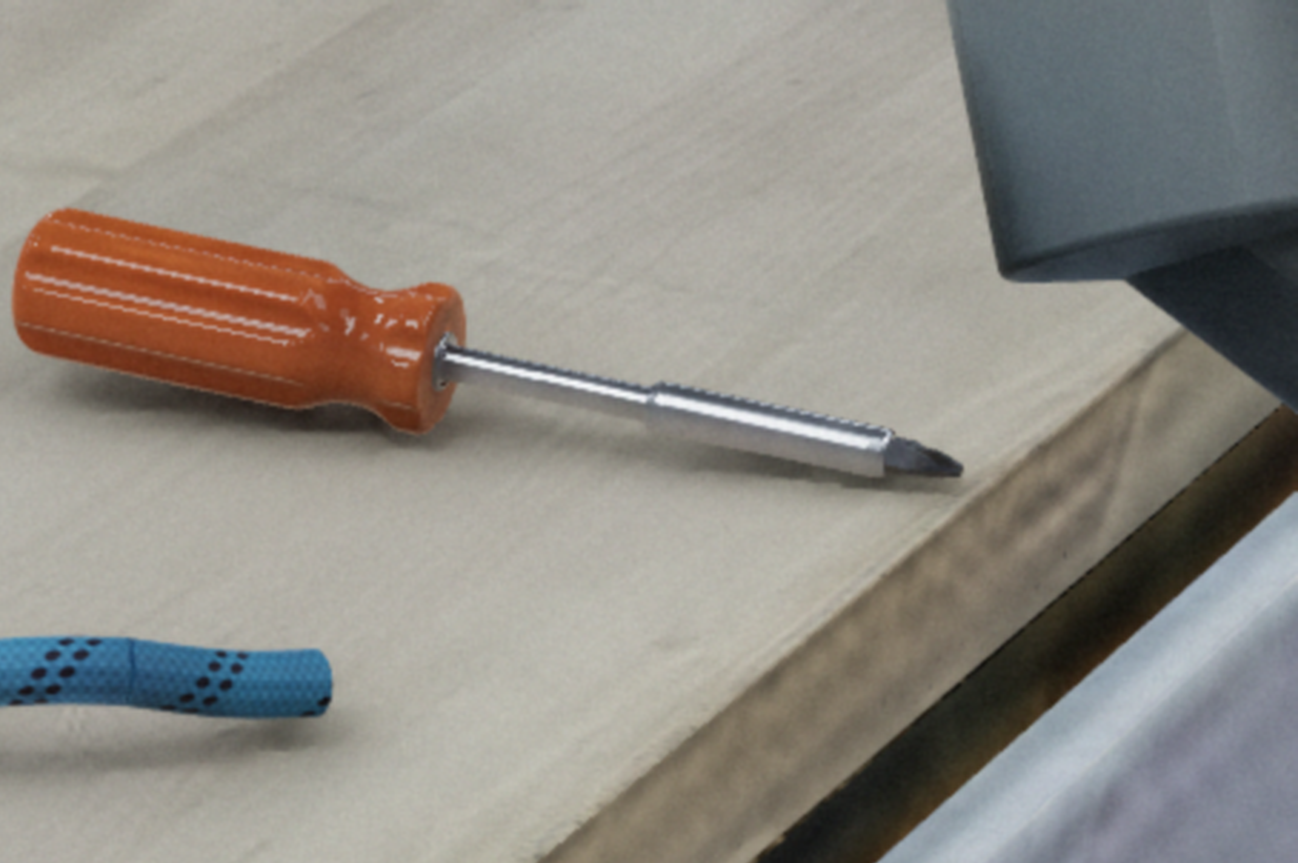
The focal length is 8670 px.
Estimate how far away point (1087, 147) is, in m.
0.93
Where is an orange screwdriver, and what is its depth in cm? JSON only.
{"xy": [261, 338], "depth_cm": 165.3}
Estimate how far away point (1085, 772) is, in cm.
163.6
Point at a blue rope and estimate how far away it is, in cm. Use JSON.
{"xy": [32, 664], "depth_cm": 150.5}
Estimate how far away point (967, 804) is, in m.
1.62
